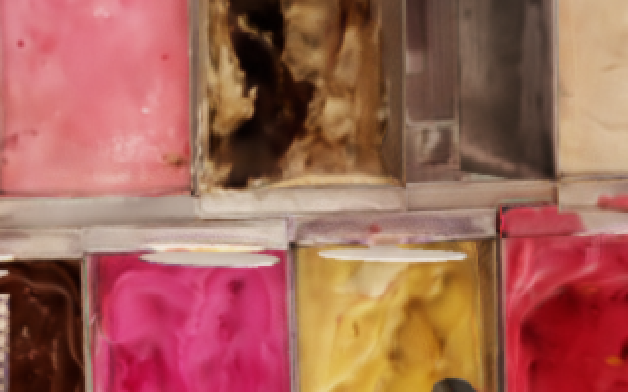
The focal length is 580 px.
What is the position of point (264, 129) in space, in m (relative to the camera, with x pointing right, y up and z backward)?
(-0.038, 0.051, -0.429)

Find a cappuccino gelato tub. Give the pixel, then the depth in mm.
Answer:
[260, 28], 463 mm

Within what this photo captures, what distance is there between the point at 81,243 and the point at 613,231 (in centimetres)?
30.1

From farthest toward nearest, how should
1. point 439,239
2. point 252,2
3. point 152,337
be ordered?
point 252,2 → point 152,337 → point 439,239

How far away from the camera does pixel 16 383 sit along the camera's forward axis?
0.381 m

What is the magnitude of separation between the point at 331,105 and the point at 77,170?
19.0 cm

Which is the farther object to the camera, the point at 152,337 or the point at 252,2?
the point at 252,2

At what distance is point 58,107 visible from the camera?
321 mm

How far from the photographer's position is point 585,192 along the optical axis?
13.40 inches

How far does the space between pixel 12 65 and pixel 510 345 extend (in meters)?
0.352

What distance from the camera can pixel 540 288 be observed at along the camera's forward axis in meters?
0.394

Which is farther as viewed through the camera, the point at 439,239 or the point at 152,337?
the point at 152,337

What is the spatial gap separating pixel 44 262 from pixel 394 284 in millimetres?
214

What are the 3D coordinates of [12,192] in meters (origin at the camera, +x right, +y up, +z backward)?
(-0.177, 0.002, -0.320)

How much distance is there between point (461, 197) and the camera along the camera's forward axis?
343mm

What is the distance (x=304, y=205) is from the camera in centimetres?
33.0

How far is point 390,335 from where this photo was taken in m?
0.396

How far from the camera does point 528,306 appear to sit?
0.405 metres
